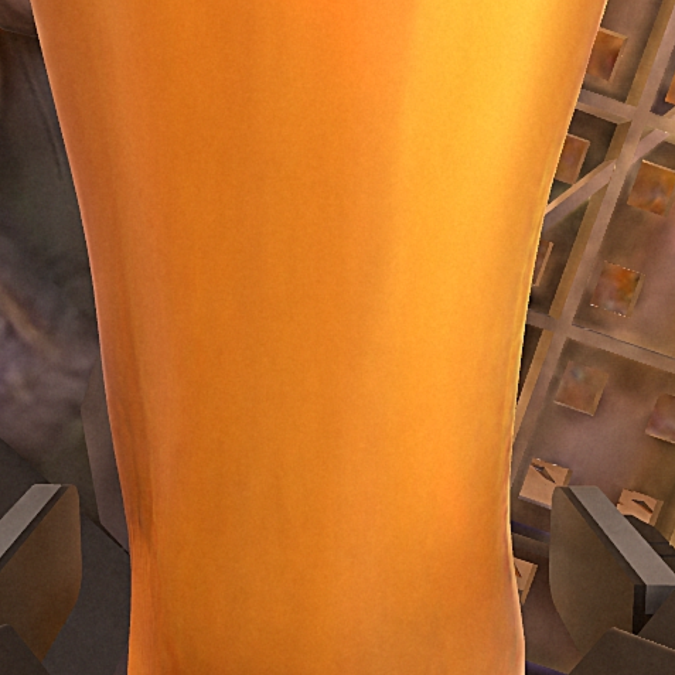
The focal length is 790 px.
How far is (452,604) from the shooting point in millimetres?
126

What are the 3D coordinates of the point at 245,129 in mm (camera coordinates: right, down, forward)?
(-11, -25, 94)

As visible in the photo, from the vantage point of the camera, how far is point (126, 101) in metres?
0.11

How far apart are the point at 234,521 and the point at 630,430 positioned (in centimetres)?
9.4

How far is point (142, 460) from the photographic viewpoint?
0.431ft

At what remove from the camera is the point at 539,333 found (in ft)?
0.53

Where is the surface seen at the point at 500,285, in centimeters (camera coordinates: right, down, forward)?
(2.5, -0.8, 12.3)

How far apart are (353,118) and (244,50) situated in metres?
0.01

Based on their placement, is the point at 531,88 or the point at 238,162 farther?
the point at 531,88

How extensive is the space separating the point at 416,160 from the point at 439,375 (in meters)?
0.03

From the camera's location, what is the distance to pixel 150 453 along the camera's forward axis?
0.13m

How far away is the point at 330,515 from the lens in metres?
0.11

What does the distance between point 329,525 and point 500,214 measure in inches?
2.03

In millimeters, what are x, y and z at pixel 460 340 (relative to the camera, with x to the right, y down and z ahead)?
(18, 0, 119)

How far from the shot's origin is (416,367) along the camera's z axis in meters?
0.11

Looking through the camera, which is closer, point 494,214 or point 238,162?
point 238,162

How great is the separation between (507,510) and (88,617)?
0.30 meters

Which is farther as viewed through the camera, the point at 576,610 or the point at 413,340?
the point at 576,610

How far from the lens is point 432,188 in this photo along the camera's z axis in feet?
0.35

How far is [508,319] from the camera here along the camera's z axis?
127 mm

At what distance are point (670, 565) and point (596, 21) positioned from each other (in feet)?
0.28
